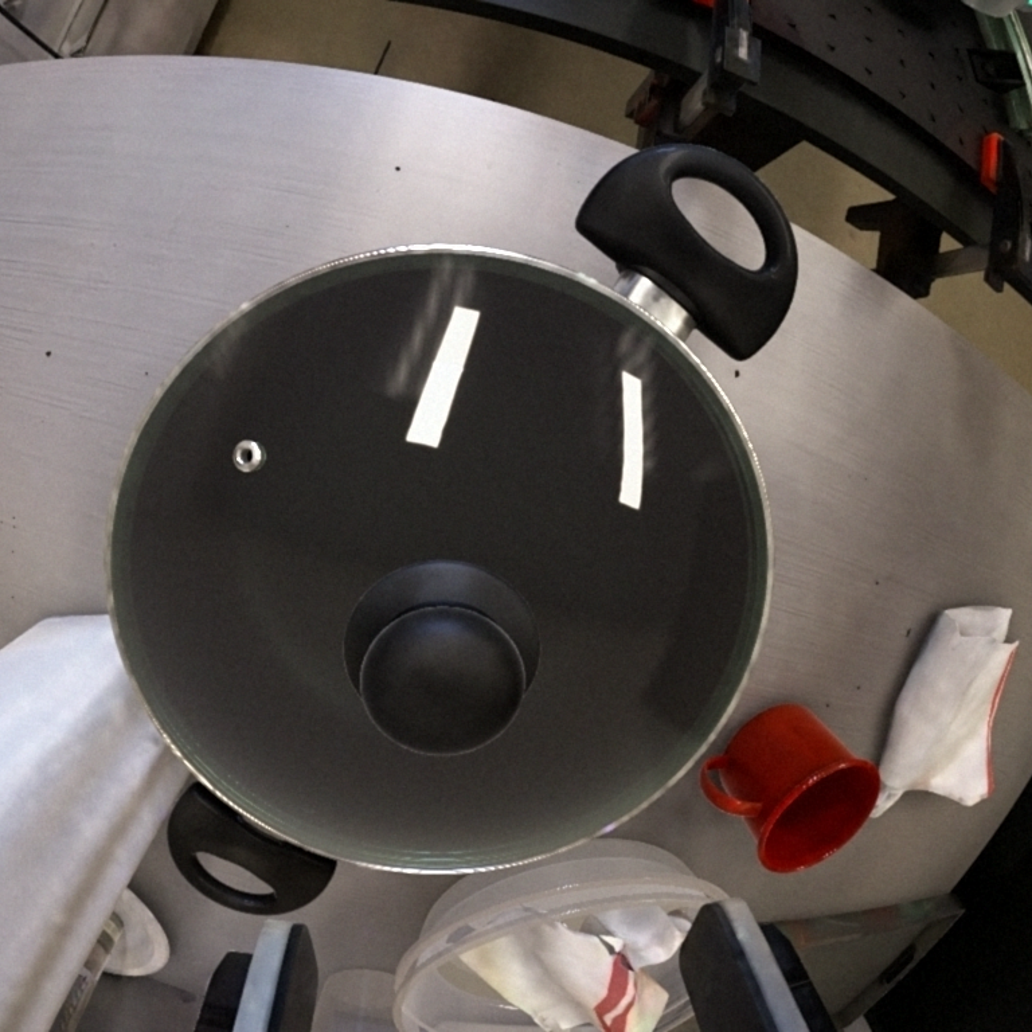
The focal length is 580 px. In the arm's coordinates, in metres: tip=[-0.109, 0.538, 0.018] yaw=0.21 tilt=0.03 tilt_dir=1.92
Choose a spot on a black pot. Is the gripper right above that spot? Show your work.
Black pot: pixel (737, 297)
Spot straight below the gripper: (480, 727)
Offset right in the image ≈ 0.091 m
Offset up in the image ≈ 0.121 m
Image right, in the arm's axes = (cos(yaw), sin(yaw)) = (cos(0.21), sin(0.21)) = (0.978, 0.208)
Image up, in the arm's axes = (-sin(yaw), cos(yaw)) = (-0.208, 0.978)
Move = offset right × image right + offset up × image up = 0.091 × (0.978, 0.208) + 0.121 × (-0.208, 0.978) = (0.064, 0.137) m
New position = tip + move = (-0.109, 0.538) + (0.064, 0.137) = (-0.045, 0.675) m
Distance to move = √(0.064² + 0.137²) = 0.151 m
Lined up (within 0.02 m)? 0.151 ≥ 0.02, so no
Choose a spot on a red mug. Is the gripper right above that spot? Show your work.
Red mug: pixel (798, 789)
Spot straight below the gripper: (480, 727)
Offset right in the image ≈ 0.188 m
Offset up in the image ≈ -0.117 m
Image right, in the arm's axes = (cos(yaw), sin(yaw)) = (cos(0.21), sin(0.21)) = (0.978, 0.208)
Image up, in the arm's axes = (-sin(yaw), cos(yaw)) = (-0.208, 0.978)
Move = offset right × image right + offset up × image up = 0.188 × (0.978, 0.208) + (-0.117) × (-0.208, 0.978) = (0.208, -0.075) m
New position = tip + move = (-0.109, 0.538) + (0.208, -0.075) = (0.099, 0.463) m
Distance to move = √(0.208² + (-0.075)²) = 0.221 m
Lined up (within 0.02 m)? 0.221 ≥ 0.02, so no
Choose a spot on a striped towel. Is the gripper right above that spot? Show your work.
Striped towel: pixel (961, 653)
Spot straight below the gripper: (480, 727)
Offset right in the image ≈ 0.366 m
Offset up in the image ≈ -0.076 m (as if seen from straight overhead; perspective puts the point's pixel above the landing spot)
Image right, in the arm's axes = (cos(yaw), sin(yaw)) = (cos(0.21), sin(0.21)) = (0.978, 0.208)
Image up, in the arm's axes = (-sin(yaw), cos(yaw)) = (-0.208, 0.978)
Move = offset right × image right + offset up × image up = 0.366 × (0.978, 0.208) + (-0.076) × (-0.208, 0.978) = (0.374, 0.002) m
New position = tip + move = (-0.109, 0.538) + (0.374, 0.002) = (0.265, 0.540) m
Distance to move = √(0.374² + 0.002²) = 0.374 m
Lined up (within 0.02 m)? 0.374 ≥ 0.02, so no
